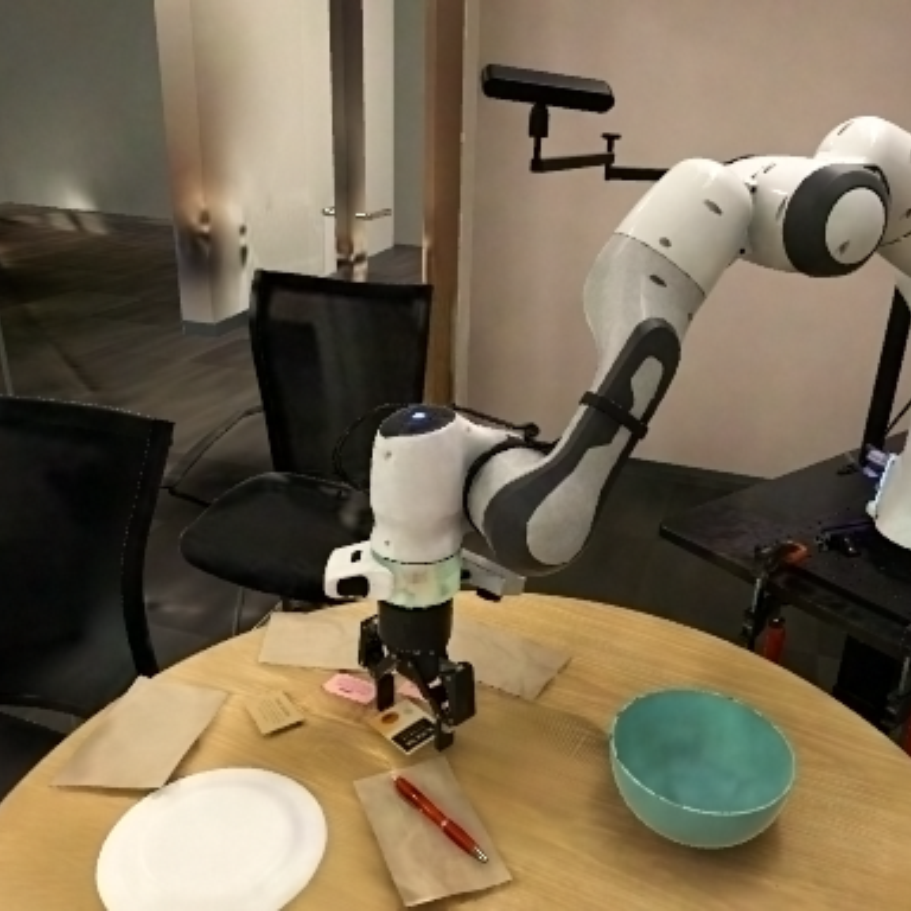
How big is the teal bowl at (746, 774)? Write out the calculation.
True size ≈ 17.2 cm
Edge pixels: (612, 767), (796, 767)
Size in the image = 796 - 612 = 184 px
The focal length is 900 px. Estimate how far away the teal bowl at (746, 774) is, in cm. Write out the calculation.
Distance = focal length * true size / size in the image = 900 * 17.2 / 184 = 84.1 cm
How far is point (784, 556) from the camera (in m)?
1.168
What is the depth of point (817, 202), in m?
0.807
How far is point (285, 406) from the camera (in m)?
2.105
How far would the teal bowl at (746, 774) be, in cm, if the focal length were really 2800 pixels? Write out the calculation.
Distance = focal length * true size / size in the image = 2800 * 17.2 / 184 = 261.7 cm
